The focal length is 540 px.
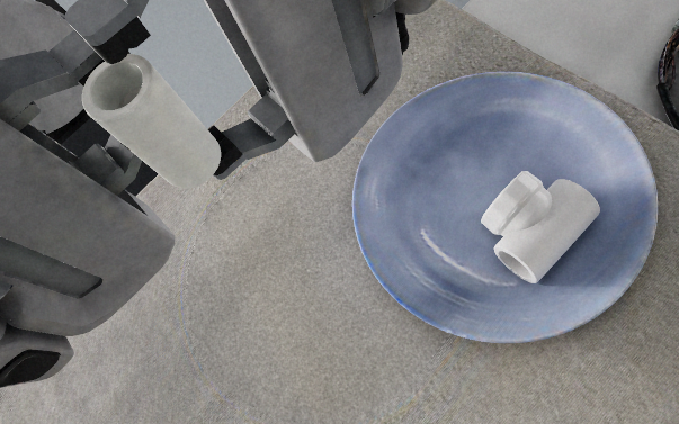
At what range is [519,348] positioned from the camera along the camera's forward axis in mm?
359

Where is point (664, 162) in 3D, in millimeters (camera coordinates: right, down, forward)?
(229, -35, 383)

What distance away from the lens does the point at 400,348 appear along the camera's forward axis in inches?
14.83

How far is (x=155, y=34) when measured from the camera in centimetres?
163.7

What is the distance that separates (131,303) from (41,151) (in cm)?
24.9

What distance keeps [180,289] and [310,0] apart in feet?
0.93

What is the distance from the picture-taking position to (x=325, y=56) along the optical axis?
249mm

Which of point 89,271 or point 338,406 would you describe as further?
point 338,406

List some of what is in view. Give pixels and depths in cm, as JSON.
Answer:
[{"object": "white tee pipe", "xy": [124, 99], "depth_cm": 21.6}]

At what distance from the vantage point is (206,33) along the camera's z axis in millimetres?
1592

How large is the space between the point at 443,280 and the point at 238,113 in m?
0.24

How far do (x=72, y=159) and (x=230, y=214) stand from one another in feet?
0.63

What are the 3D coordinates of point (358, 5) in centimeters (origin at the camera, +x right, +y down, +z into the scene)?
(0.9, -9.3, 24.6)

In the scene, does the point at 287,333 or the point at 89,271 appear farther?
the point at 287,333

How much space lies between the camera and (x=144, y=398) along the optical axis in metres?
0.41

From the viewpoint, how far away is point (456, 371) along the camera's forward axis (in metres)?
0.36

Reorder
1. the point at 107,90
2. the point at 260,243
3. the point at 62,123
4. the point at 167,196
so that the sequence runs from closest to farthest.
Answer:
the point at 107,90, the point at 260,243, the point at 167,196, the point at 62,123

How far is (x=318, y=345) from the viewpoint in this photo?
39.0 cm
